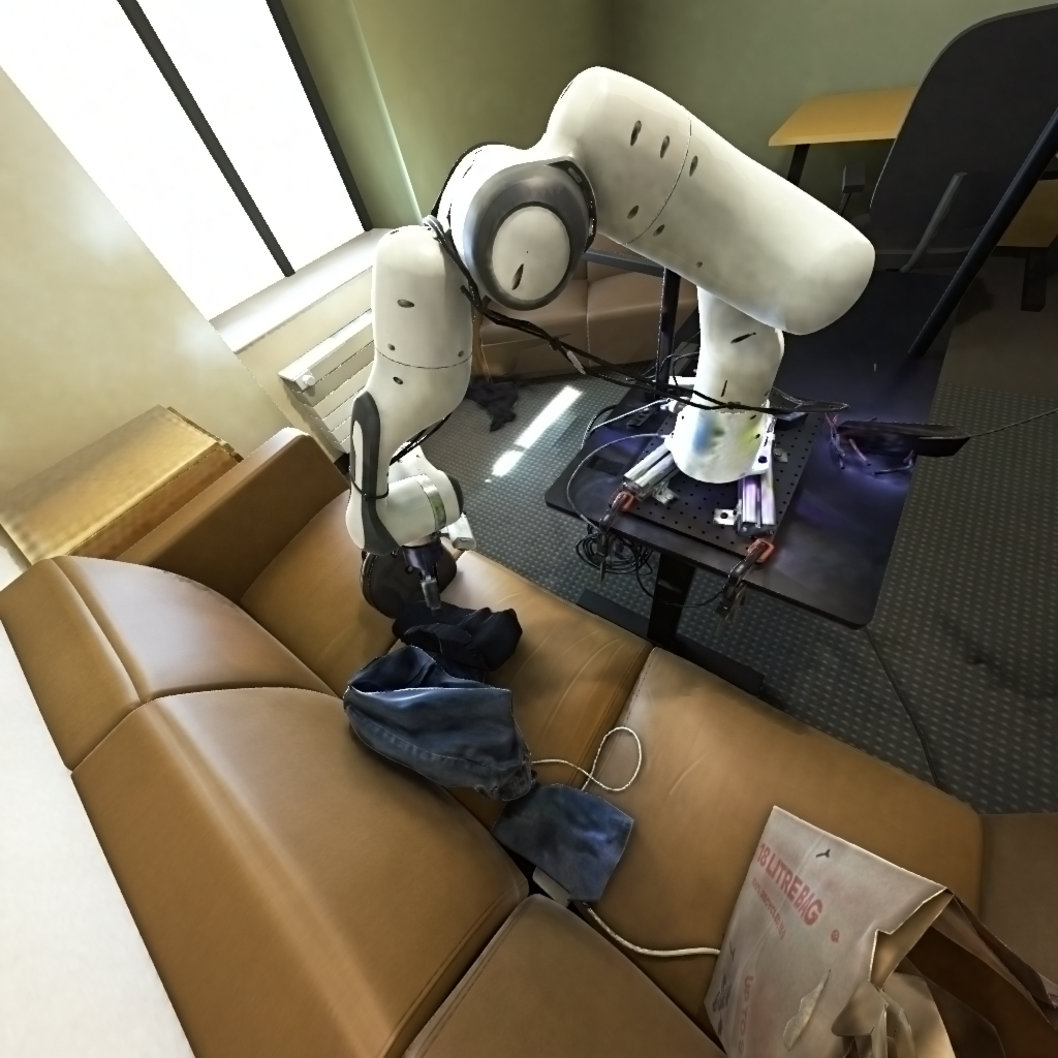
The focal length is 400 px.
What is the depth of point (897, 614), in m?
1.290
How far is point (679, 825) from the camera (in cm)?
70.4
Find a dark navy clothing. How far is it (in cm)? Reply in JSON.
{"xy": [447, 631], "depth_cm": 85.4}
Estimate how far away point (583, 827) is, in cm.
73.2
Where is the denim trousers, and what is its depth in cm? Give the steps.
Pixel: (461, 721)
Endpoints: (368, 664), (619, 858)
Size in pixels = √((619 - 368)² + (858 - 664)²) = 317 px
True size ≈ 56.1 cm
Depth = focal length · true size / size in pixels = 400 · 56.1 / 317 = 70.8 cm
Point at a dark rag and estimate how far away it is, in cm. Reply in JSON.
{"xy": [500, 407], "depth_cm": 226.1}
